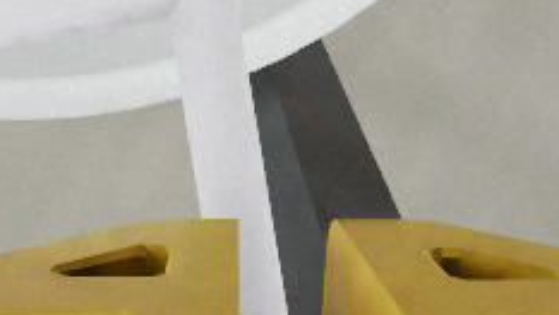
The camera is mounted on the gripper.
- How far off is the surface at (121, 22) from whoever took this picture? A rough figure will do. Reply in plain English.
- Around 0.09 m.
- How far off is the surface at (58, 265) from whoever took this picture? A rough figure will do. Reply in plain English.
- Around 0.07 m.
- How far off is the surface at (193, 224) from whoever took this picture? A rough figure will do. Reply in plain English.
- Around 0.08 m.
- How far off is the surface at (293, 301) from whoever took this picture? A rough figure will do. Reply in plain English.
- Around 0.43 m.
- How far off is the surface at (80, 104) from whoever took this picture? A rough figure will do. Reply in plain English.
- Around 0.55 m.
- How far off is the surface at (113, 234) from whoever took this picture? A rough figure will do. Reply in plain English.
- Around 0.08 m.
